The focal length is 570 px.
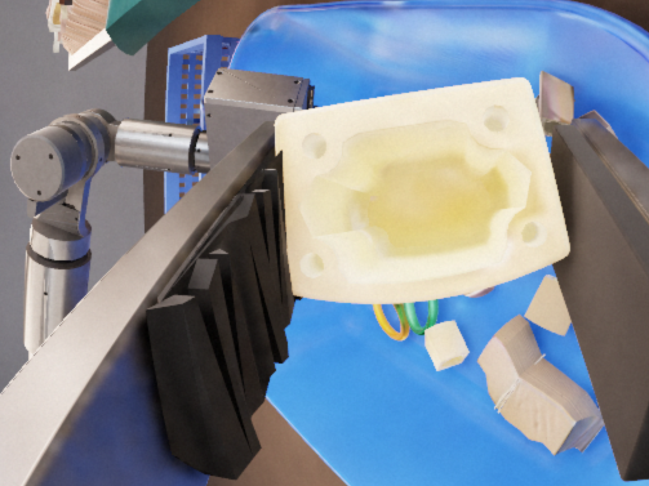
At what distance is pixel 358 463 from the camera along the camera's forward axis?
1.800ft

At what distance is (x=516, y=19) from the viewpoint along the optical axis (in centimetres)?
31.5

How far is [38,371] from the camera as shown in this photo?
0.115 ft

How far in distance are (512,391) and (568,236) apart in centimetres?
45.7

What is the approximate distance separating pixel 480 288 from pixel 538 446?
0.51 m

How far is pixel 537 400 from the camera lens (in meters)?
0.46

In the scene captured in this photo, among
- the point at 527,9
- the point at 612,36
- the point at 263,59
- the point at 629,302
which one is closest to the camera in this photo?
the point at 629,302

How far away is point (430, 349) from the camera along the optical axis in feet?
1.92

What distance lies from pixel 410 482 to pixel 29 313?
0.41 meters

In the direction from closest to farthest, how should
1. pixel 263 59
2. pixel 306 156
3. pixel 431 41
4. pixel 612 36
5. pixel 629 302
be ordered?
pixel 629 302, pixel 306 156, pixel 612 36, pixel 431 41, pixel 263 59

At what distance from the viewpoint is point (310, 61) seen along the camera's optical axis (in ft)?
2.14

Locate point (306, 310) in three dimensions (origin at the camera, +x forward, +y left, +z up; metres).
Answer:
(0.767, 0.025, -0.090)

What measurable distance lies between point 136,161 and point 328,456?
34.9 centimetres

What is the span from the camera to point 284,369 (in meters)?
0.71

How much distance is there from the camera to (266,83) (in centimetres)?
46.7

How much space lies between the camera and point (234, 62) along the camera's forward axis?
66.3 centimetres

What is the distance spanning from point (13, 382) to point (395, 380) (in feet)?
2.08

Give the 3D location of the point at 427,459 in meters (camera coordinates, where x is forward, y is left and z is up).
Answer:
(0.530, -0.096, -0.216)

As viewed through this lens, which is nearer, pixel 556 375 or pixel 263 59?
pixel 556 375

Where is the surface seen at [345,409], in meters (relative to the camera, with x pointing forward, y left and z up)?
(0.622, -0.019, -0.186)

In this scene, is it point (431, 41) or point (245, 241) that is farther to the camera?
point (431, 41)

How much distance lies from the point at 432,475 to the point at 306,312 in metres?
0.31

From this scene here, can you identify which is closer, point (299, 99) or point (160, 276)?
point (160, 276)
